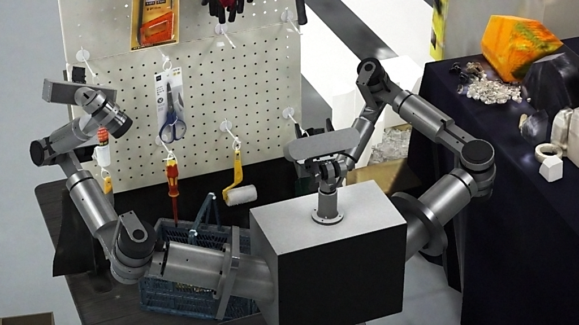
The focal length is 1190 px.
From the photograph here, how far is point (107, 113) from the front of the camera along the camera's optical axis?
92.60 inches

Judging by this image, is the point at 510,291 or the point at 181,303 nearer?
the point at 181,303

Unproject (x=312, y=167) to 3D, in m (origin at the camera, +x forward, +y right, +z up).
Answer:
(2.388, 0.047, -0.011)

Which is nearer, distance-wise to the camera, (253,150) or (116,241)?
(116,241)

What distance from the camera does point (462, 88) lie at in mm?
3963

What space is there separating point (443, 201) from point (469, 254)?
4.662 feet

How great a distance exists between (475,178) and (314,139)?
45.1 cm

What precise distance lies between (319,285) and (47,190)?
52.39 inches

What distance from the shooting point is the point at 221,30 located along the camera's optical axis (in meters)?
2.93

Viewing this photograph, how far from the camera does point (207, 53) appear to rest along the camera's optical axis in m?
2.96

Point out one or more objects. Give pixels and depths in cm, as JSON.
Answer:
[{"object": "blue scissors", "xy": [167, 85], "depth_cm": 285.7}, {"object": "paint roller", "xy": [240, 193], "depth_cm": 310.3}]

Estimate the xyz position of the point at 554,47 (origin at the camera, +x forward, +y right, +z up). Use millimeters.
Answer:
(3889, 867, 376)

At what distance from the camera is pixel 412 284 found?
4.24 meters

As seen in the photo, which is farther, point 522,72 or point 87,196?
point 522,72

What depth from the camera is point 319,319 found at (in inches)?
99.14

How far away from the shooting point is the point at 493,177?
8.783 ft

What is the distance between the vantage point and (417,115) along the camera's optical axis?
270.5cm

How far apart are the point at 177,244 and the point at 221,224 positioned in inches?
32.75
